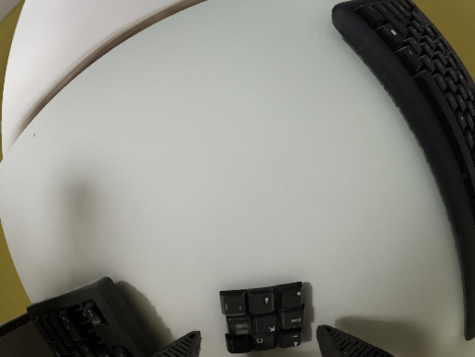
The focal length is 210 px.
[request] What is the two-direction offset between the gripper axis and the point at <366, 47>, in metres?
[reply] Go 0.085 metres right and 0.183 metres up.
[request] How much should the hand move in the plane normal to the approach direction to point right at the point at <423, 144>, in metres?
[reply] It's 0.132 metres right and 0.112 metres up.
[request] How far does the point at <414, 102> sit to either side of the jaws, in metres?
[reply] Close to 0.118 metres right.
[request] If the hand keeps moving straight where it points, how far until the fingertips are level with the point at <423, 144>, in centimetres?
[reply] Looks like 3.3 centimetres.
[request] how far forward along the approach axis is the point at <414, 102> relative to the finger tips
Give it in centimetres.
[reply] Close to 3.2 centimetres.
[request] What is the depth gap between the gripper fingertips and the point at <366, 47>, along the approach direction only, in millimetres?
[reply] Close to 47 millimetres.
